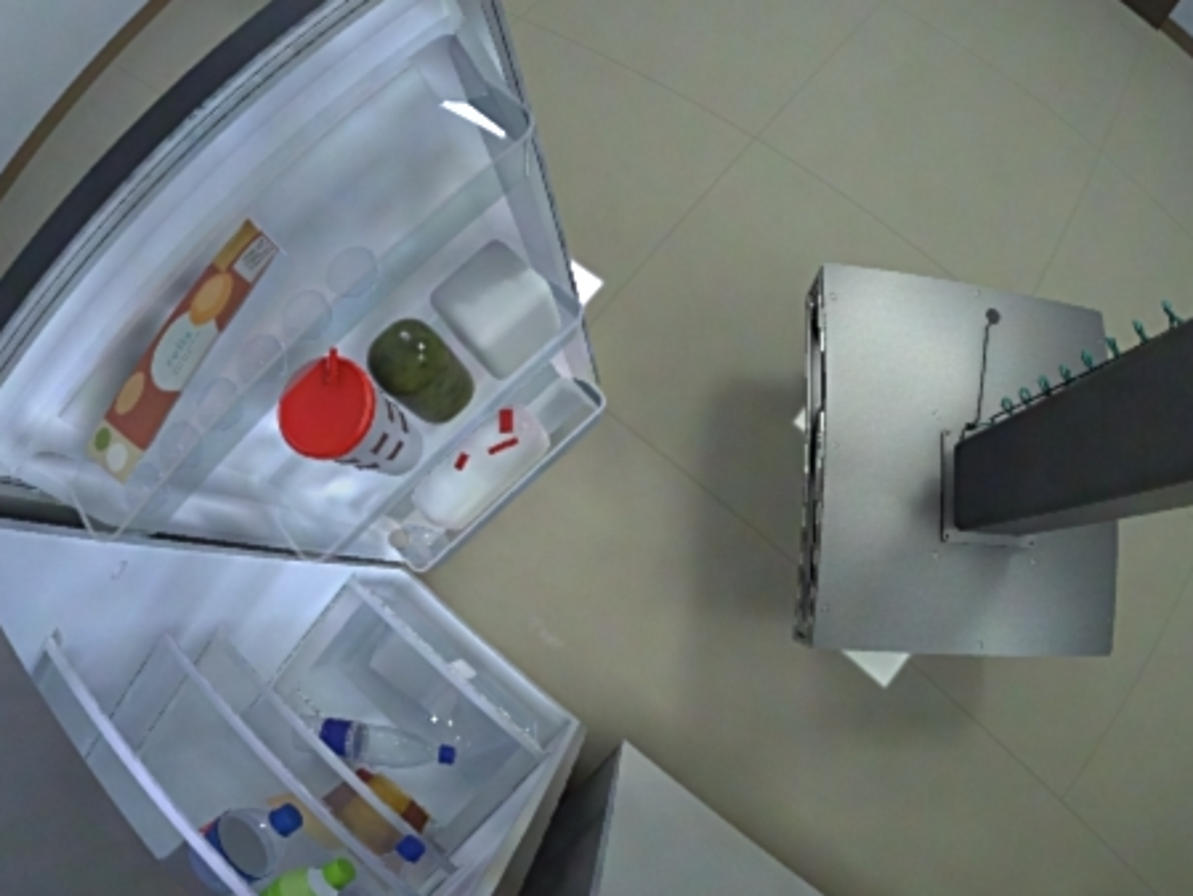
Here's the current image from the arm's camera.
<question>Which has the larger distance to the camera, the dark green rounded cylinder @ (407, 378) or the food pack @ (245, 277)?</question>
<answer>dark green rounded cylinder</answer>
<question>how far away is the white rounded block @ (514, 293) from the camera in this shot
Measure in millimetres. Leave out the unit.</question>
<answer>665</answer>
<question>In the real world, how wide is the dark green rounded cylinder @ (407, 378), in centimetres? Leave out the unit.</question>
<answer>7.2</answer>
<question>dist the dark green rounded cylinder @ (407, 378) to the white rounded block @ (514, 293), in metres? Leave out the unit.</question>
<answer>0.142</answer>
